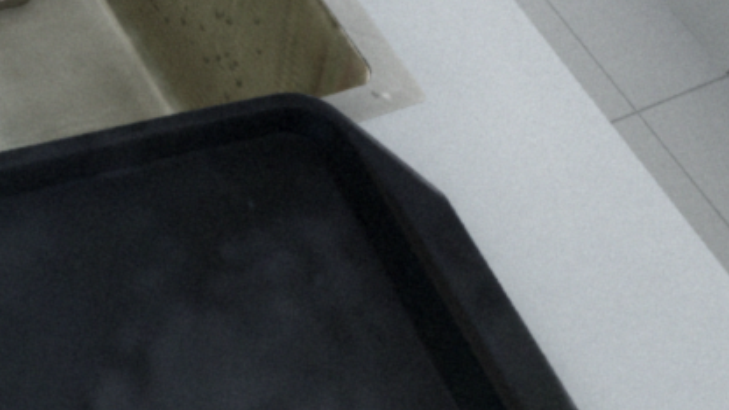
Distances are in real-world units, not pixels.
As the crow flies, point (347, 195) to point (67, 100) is 0.282 m.
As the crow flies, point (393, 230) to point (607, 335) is 0.127 m.
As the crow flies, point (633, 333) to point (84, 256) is 0.272 m.
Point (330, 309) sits 0.422 m from the camera.
